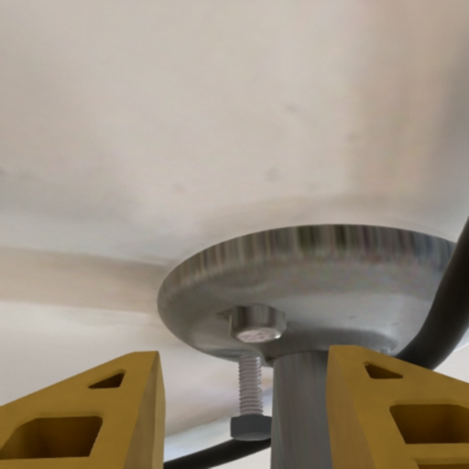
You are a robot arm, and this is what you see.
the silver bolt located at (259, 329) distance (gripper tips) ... 0.4 inches
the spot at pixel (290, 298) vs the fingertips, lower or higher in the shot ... higher
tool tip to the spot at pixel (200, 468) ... 6.1 inches
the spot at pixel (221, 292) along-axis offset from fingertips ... 0.5 inches
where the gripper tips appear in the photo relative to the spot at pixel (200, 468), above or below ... above
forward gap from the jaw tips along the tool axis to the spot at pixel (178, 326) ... 0.9 inches
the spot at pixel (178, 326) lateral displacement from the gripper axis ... left 0.5 inches
